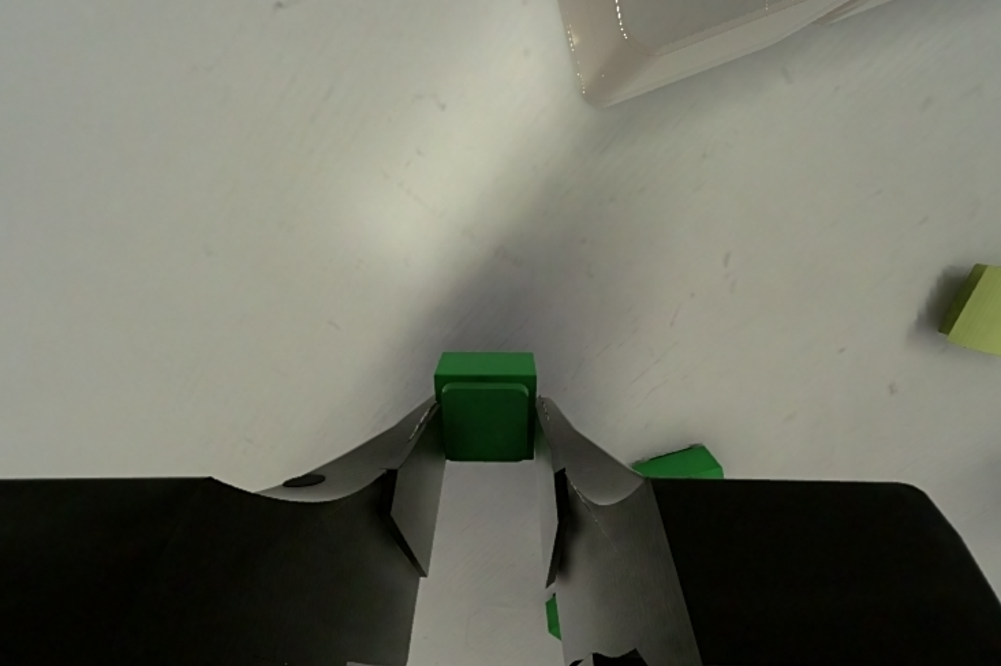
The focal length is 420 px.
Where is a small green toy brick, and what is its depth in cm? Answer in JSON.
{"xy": [496, 397], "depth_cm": 12.7}
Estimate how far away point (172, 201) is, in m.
0.17
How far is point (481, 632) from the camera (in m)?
0.27
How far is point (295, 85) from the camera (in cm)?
15.6
